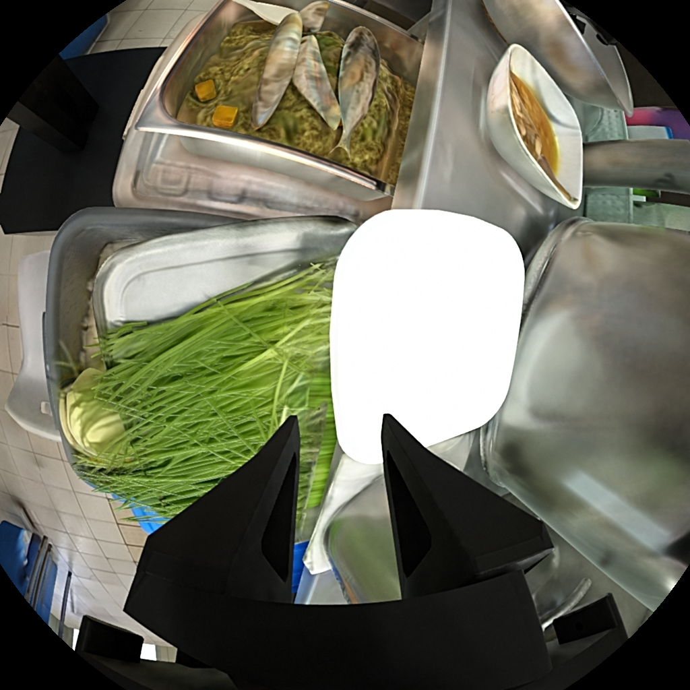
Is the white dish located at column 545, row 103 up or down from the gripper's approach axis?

It's up in the gripper's frame.

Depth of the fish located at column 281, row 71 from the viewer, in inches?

I'd estimate 6.5 inches.

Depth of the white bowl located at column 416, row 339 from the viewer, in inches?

I'd estimate 8.1 inches.

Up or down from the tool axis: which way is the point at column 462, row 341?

The gripper should go down.

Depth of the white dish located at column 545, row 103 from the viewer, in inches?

I'd estimate 6.8 inches.

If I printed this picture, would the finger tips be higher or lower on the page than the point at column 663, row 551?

The finger tips are higher in the picture.

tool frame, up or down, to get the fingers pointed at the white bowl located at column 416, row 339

The gripper should go down.

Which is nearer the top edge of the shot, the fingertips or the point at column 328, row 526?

The fingertips are nearer the top of the shot than the point at column 328, row 526.

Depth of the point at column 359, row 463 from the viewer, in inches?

I'd estimate 8.8 inches.

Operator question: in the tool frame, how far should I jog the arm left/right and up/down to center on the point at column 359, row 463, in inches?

It's 0.7 inches right and 4.4 inches down in the gripper's frame.

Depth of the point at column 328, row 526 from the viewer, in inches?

I'd estimate 8.9 inches.

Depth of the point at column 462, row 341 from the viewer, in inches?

I'd estimate 8.5 inches.

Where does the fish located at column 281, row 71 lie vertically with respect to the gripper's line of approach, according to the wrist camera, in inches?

Should be 8.7 inches up.

